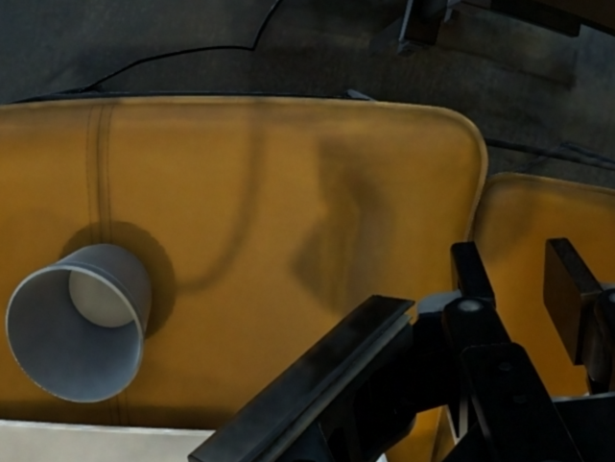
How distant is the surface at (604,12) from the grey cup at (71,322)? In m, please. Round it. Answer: 0.37 m
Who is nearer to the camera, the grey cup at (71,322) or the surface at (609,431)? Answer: The surface at (609,431)
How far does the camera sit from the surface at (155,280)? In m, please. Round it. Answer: 0.35 m
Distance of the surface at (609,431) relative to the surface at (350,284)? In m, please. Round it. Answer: 0.25 m
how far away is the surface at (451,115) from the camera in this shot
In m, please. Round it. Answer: 0.32 m
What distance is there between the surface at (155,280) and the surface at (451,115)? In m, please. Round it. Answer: 0.20 m
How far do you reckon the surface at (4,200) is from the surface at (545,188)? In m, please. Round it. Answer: 0.33 m
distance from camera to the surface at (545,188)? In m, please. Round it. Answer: 0.34 m
